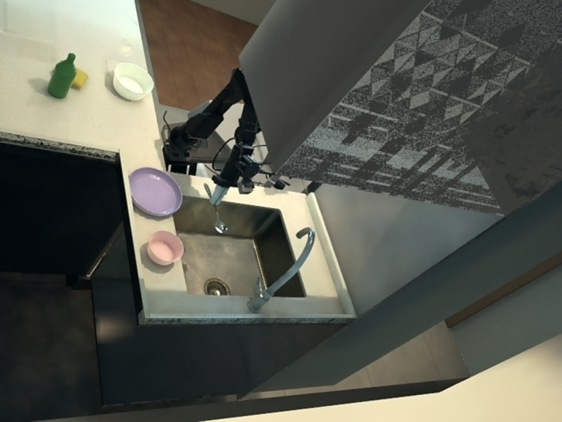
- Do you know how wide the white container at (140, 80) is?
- About 0.16m.
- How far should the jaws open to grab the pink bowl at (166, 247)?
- About 0.12m.
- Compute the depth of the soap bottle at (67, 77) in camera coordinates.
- About 1.91m.
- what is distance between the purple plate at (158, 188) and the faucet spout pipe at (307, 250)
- About 0.60m.
